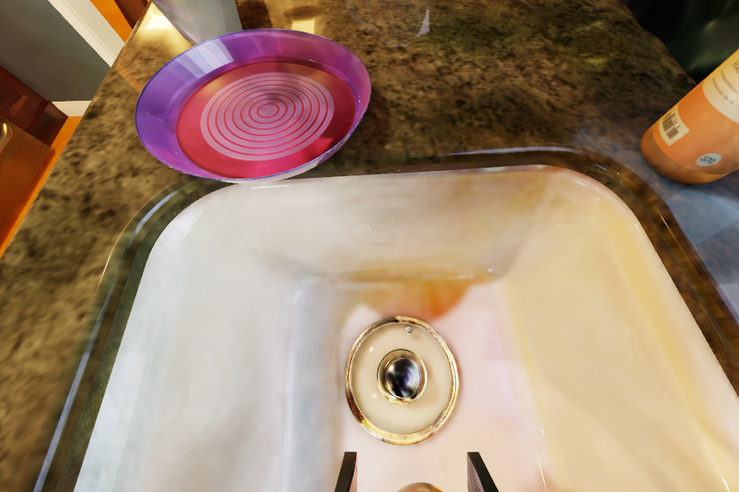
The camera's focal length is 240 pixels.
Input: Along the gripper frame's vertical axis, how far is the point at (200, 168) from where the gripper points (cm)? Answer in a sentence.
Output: For the arm to point straight at the point at (200, 168), its up/down shift in the end effector's frame is 20.1 centimetres up.
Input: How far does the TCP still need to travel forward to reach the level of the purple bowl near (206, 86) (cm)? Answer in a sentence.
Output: The purple bowl near (206, 86) lies ahead of the gripper tips, along the gripper axis, by 4.4 centimetres.
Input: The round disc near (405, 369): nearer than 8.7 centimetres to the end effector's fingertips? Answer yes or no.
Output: no
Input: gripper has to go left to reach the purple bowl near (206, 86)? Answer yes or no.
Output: yes
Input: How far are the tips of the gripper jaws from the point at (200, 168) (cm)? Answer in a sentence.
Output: The straight-line distance between the gripper tips and the point at (200, 168) is 25.9 centimetres.
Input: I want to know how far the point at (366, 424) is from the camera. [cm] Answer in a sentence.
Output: The z-distance from the camera to the point at (366, 424) is 30.7 centimetres.
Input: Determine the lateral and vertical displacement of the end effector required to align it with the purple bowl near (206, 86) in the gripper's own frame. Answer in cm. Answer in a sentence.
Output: To line the gripper up with the purple bowl near (206, 86) in its own frame, it should move 18.9 centimetres to the left and 29.7 centimetres up.
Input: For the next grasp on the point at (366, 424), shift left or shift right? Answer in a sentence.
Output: The lateral correction needed for the point at (366, 424) is to the left.
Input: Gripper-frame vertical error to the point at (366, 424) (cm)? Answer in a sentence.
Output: In the tool frame, the vertical correction needed to align with the point at (366, 424) is 6.7 centimetres down.
